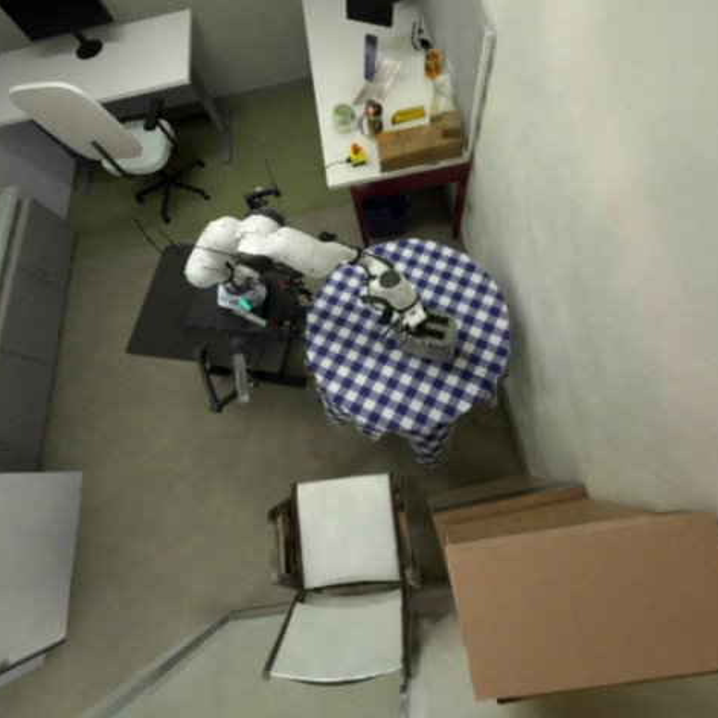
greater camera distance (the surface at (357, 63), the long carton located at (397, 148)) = the surface at (357, 63)
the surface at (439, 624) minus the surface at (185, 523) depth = -0.81 m
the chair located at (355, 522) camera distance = 1.59 m
